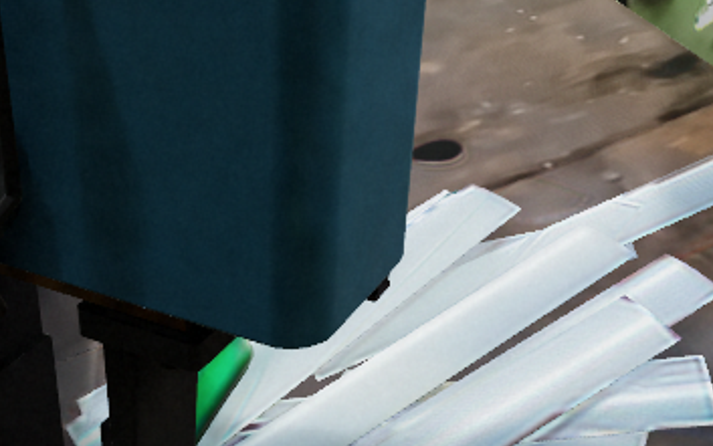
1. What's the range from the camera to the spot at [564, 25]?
16.7 inches
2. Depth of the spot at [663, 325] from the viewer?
10.1 inches
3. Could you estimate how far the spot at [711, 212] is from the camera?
11.9 inches
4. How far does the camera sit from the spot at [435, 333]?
10.7 inches
